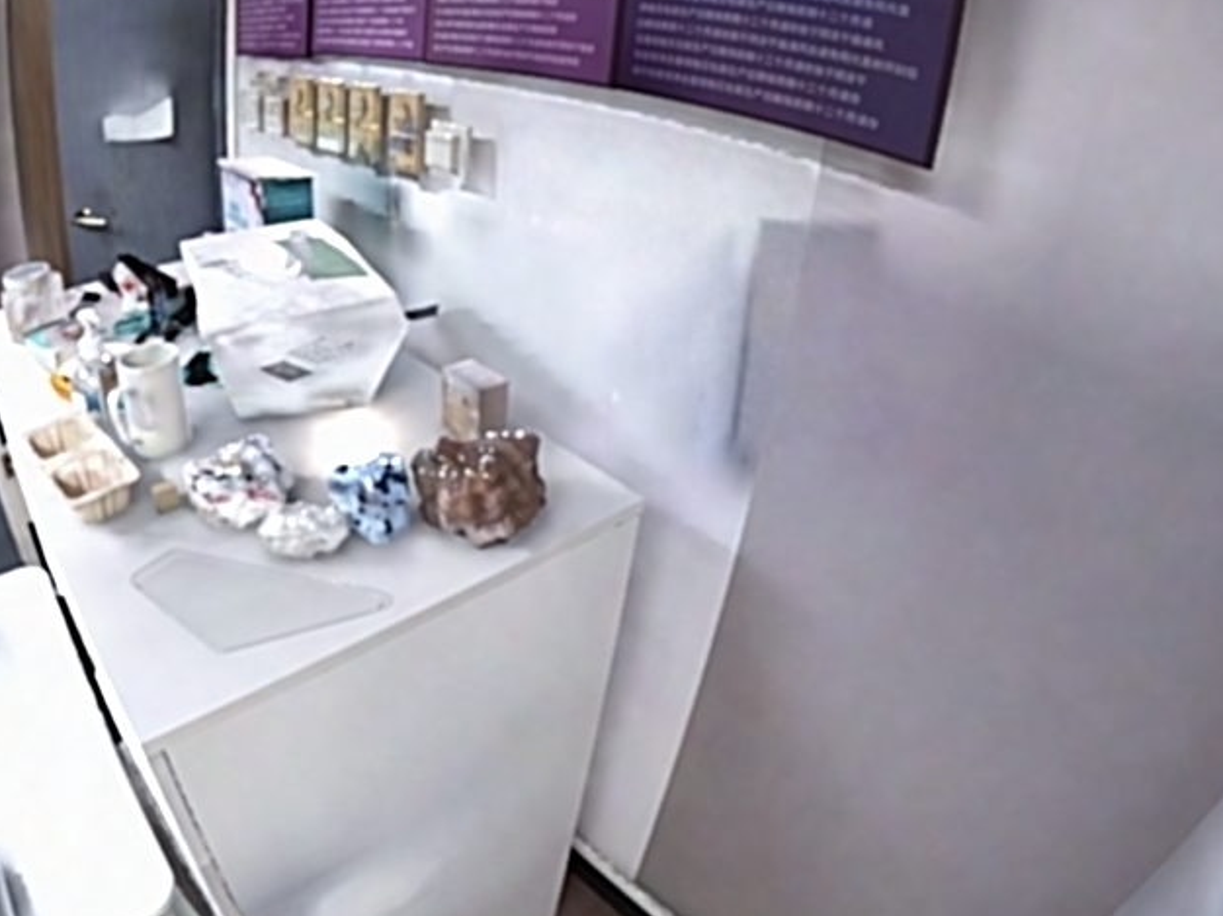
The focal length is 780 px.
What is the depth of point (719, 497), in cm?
100.1
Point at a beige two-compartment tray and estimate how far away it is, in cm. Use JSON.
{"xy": [110, 475], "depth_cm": 83.3}
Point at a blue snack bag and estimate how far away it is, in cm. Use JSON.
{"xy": [378, 500], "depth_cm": 76.1}
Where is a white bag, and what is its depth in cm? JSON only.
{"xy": [262, 333], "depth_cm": 88.9}
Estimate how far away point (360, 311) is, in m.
0.919
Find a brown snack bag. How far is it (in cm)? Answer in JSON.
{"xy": [450, 481], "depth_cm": 76.2}
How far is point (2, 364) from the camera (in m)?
1.108
